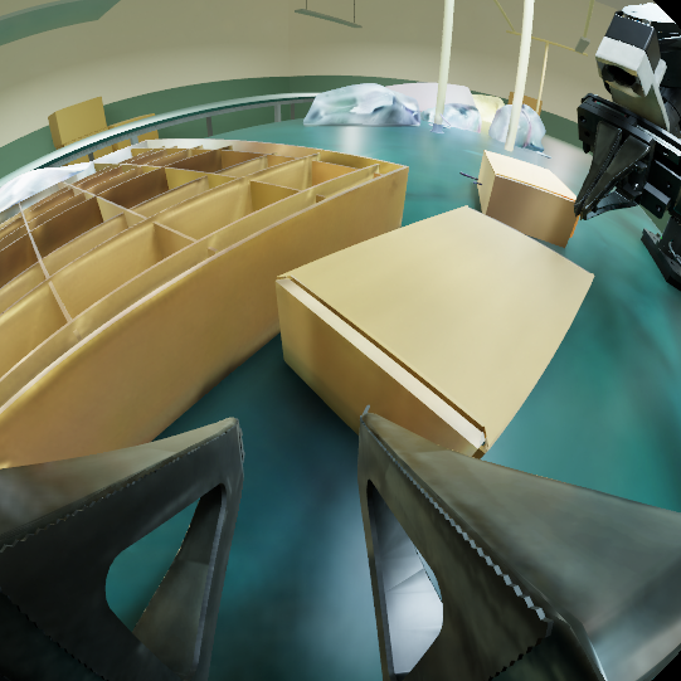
Prompt: From where this photo was taken, how far away is the brown cardboard box at x=462, y=371?
Response: roughly 10.4 cm

Prompt: How far from the brown cardboard box at x=462, y=371 is the point at x=264, y=237?
Response: roughly 10.4 cm

Prompt: Can you tell how far the point at x=14, y=275 is from the camera?
Response: roughly 18.2 cm

Prompt: For the log: distance between the point at x=631, y=188 and the point at x=295, y=309?
Response: roughly 27.1 cm

Prompt: In this image, which is closer: the point at x=375, y=256 or the point at x=496, y=344?
Response: the point at x=496, y=344

